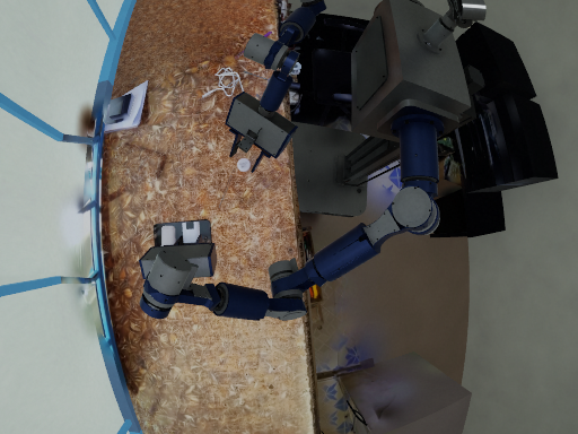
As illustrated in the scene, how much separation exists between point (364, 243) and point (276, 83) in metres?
0.342

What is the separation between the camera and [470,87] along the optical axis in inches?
19.82

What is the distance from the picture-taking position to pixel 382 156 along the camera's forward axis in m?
1.013

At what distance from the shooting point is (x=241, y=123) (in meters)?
0.576

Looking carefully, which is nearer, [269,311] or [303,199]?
[269,311]

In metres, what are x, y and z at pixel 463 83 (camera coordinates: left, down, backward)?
(-0.374, -0.287, -0.430)

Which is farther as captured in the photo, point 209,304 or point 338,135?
point 338,135

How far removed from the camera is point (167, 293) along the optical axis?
0.332 metres

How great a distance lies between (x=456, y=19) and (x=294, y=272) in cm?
59.7

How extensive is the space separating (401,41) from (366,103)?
7.07 inches

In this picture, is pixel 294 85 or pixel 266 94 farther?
pixel 294 85

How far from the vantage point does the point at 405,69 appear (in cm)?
40.5

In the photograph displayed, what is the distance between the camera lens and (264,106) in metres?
0.517

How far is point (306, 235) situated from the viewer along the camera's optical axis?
1.368m

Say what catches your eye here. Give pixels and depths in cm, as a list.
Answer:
- white curved plastic cover [193,234]: 64.6 cm

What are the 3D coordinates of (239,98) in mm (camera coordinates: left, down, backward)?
(108, -261, -538)

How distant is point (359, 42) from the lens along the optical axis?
617 millimetres

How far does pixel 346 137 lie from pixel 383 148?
1.625 feet
